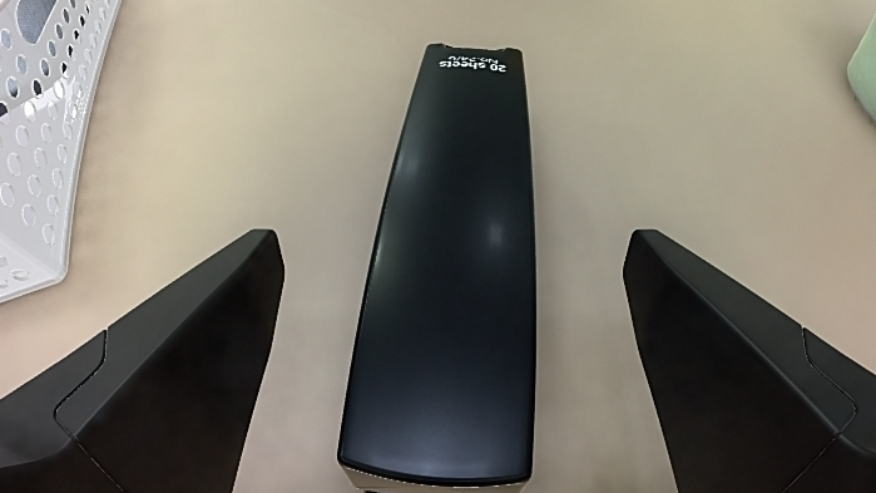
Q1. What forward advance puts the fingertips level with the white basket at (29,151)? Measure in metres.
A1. That'd be 0.044 m.

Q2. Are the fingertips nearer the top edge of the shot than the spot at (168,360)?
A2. Yes.

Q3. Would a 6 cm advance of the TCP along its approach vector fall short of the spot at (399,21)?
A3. yes

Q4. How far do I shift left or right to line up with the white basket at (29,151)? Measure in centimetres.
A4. That's 14.0 cm to the left.

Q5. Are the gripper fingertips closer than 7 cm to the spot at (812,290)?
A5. no

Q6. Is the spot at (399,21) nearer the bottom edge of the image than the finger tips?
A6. No.

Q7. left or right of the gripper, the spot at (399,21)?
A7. Easy: left.

